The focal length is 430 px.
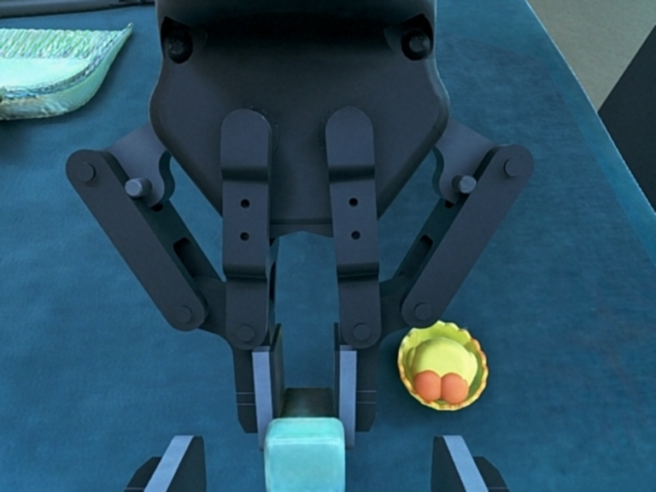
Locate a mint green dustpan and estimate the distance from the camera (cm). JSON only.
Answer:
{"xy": [26, 79], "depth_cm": 33.9}

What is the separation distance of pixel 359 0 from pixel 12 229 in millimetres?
297

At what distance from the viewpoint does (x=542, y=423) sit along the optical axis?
222mm

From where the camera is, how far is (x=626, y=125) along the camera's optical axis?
0.476 metres

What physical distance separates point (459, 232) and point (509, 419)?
15.0 centimetres

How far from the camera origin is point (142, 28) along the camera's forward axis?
1.359 ft

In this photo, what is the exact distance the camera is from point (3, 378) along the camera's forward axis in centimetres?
23.3

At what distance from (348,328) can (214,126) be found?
0.226 ft

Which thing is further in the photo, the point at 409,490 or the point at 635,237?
the point at 635,237

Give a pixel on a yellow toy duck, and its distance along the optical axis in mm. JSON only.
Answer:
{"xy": [444, 364], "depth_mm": 210}

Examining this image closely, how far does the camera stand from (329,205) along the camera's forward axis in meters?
0.121

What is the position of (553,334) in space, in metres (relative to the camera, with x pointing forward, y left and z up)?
(0.248, -0.131, -0.051)

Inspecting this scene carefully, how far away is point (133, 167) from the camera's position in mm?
125

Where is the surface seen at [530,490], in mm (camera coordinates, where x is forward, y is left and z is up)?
(206, -97, -118)

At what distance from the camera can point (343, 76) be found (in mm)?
113

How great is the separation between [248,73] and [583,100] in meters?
0.351

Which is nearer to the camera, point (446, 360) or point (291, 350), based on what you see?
point (446, 360)

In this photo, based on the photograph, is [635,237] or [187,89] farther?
[635,237]

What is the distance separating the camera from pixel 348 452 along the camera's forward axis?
0.704 ft
